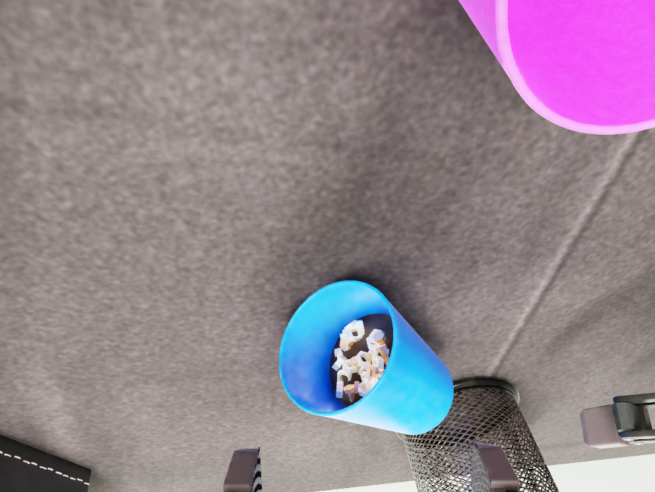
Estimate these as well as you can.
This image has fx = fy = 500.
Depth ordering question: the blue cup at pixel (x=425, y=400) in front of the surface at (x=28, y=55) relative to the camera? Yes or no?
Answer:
no
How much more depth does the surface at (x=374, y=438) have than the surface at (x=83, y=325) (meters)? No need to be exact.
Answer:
roughly 0.13 metres
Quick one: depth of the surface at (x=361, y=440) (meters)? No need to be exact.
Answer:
roughly 0.36 metres
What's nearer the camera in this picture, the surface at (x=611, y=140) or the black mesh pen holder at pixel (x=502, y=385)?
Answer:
the surface at (x=611, y=140)
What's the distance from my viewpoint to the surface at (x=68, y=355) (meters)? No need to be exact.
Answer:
roughly 0.24 metres
